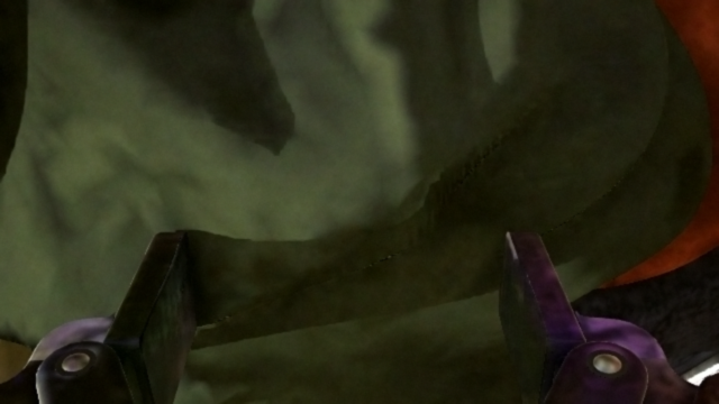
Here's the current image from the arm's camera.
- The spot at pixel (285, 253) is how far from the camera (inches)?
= 5.5
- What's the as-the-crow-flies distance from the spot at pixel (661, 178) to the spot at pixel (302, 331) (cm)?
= 10.4
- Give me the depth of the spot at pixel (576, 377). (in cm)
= 9.9
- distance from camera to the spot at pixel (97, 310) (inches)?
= 6.1
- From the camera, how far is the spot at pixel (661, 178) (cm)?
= 18.1
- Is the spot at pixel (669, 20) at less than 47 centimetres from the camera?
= Yes.
